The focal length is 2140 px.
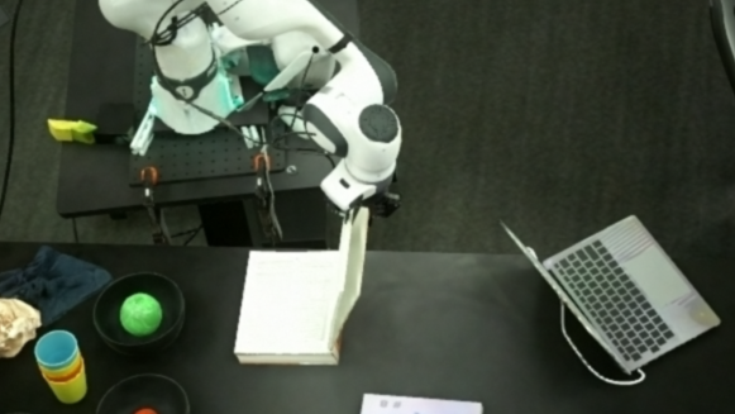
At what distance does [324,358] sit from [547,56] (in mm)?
1685

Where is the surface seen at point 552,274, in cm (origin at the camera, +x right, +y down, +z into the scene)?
(34.4, 12.5, 399.8)

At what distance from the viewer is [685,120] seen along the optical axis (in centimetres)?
519.8

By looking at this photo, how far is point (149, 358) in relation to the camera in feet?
13.078

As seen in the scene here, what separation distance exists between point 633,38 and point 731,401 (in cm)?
177.3

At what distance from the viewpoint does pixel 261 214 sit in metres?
4.126

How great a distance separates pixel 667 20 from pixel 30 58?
5.389ft

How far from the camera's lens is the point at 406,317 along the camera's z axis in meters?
3.987

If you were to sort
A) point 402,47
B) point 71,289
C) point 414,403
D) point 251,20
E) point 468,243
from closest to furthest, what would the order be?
point 251,20
point 414,403
point 71,289
point 468,243
point 402,47

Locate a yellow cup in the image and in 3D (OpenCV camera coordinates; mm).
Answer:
(71, 395), at (-542, 345, 3908)

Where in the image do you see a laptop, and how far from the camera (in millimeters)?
(634,303), 3935 millimeters

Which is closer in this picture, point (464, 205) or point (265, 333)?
point (265, 333)

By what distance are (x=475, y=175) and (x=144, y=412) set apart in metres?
1.526

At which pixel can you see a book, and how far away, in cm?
[284,293], 401.3 cm

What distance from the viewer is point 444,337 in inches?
155.44

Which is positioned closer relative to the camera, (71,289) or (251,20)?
(251,20)

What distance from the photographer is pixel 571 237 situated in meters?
5.004

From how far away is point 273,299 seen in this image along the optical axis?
13.143ft

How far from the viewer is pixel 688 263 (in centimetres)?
399.9

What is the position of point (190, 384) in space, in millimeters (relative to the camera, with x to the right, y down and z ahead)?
(-326, 327, 3939)
